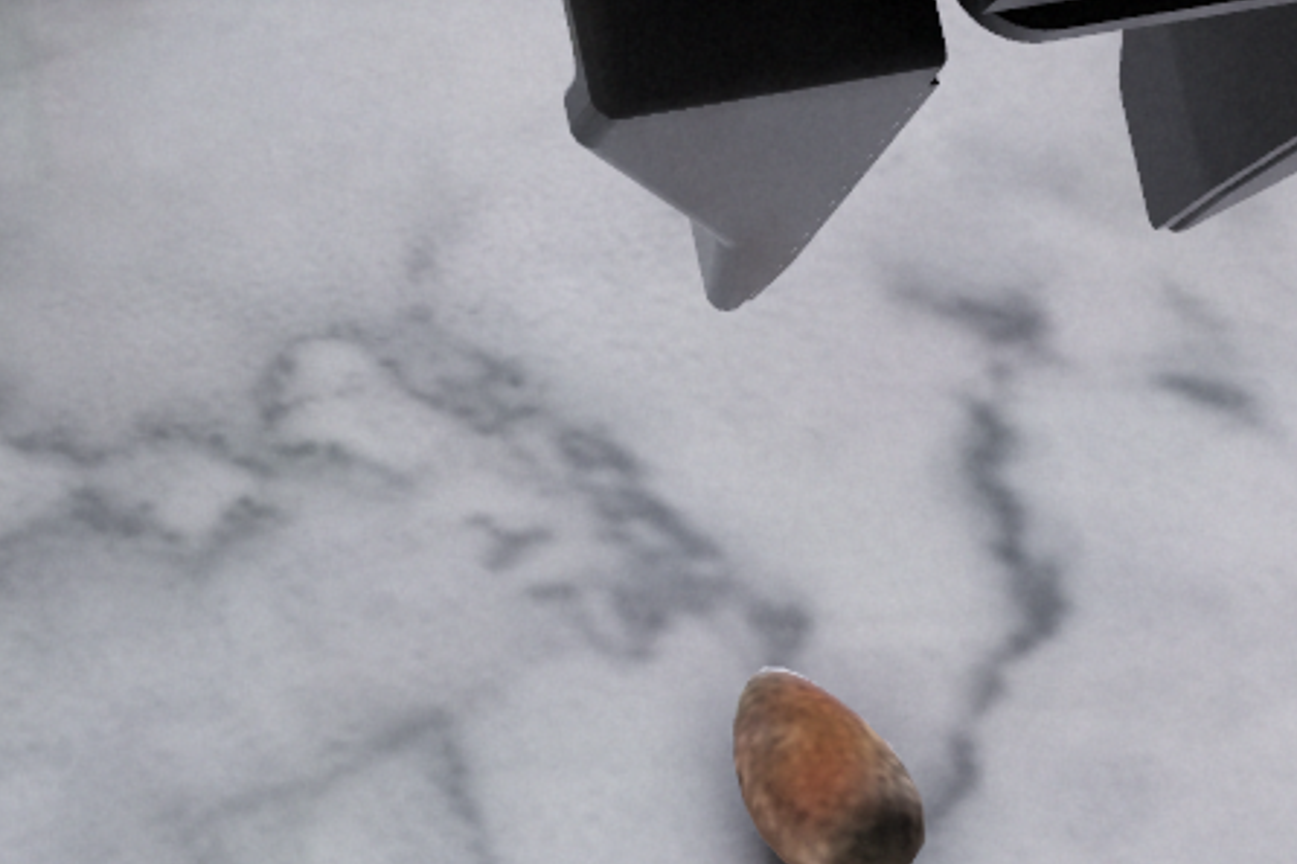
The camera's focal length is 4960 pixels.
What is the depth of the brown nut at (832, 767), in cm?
38.2
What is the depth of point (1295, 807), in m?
0.395
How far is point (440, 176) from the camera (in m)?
0.436
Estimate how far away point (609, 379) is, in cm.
42.0
